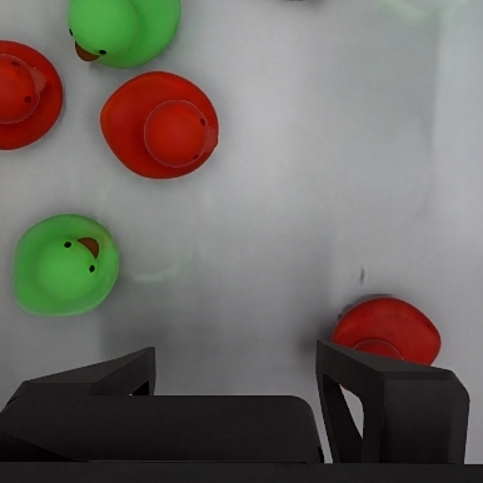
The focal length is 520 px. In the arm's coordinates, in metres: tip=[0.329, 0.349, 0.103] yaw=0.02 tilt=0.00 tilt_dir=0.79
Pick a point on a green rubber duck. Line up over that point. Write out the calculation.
Green rubber duck: at (68, 267)
Going straight down, the gripper lands at: (234, 292)
Error right in the picture ≈ -0.069 m
Error up in the picture ≈ 0.028 m
Picture right, in the arm's axes = (cos(yaw), sin(yaw)) = (cos(0.02), sin(0.02)) = (1.000, 0.020)
Picture up, in the arm's axes = (-sin(yaw), cos(yaw)) = (-0.020, 1.000)
Move = error right * picture right + error up * picture up = -0.069 * (1.000, 0.020) + 0.028 * (-0.020, 1.000) = (-0.070, 0.027) m
Target = tip + move = (0.329, 0.349) + (-0.070, 0.027) = (0.259, 0.376) m
Distance to move = sqrt((-0.070)^2 + 0.027^2) = 0.075 m
Lined up already (within 0.02 m)? 0.075 >= 0.02, so no
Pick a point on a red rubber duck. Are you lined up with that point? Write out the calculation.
Red rubber duck: at (5, 101)
Going straight down, the gripper lands at: (234, 292)
Error right in the picture ≈ -0.090 m
Error up in the picture ≈ 0.097 m
Picture right, in the arm's axes = (cos(yaw), sin(yaw)) = (cos(0.02), sin(0.02)) = (1.000, 0.020)
Picture up, in the arm's axes = (-sin(yaw), cos(yaw)) = (-0.020, 1.000)
Move = error right * picture right + error up * picture up = -0.090 * (1.000, 0.020) + 0.097 * (-0.020, 1.000) = (-0.092, 0.095) m
Target = tip + move = (0.329, 0.349) + (-0.092, 0.095) = (0.237, 0.444) m
Distance to move = sqrt((-0.092)^2 + 0.095^2) = 0.132 m
Lined up (within 0.02 m)? 0.132 >= 0.02, so no
